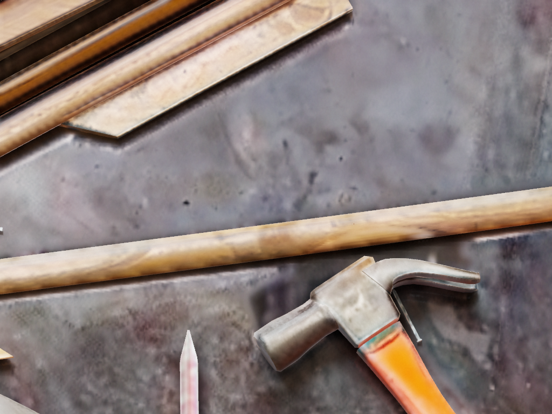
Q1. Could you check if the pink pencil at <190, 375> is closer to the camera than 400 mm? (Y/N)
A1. N.

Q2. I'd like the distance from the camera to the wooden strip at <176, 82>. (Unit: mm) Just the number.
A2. 994

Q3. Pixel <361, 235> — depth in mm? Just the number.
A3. 966

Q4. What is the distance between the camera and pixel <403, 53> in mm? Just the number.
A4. 1008

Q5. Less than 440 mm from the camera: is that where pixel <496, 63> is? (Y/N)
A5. N.

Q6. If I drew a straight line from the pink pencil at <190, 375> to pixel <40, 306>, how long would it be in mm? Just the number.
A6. 86

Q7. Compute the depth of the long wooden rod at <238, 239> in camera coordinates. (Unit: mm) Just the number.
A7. 964

